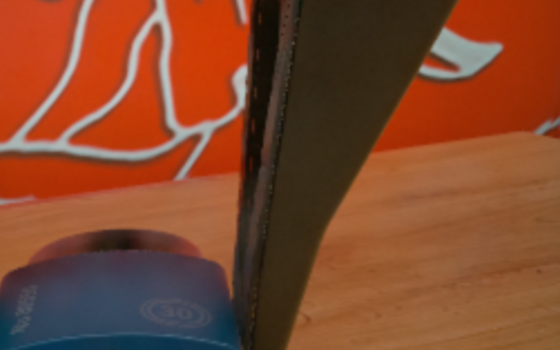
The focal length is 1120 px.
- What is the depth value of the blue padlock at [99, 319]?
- 15.4cm
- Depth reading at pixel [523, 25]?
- 73.1cm
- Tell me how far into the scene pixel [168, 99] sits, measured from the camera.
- 61.1cm
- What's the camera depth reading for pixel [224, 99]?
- 62.8cm
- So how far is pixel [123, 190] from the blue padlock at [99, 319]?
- 43.1cm
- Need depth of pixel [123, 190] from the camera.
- 58.1cm
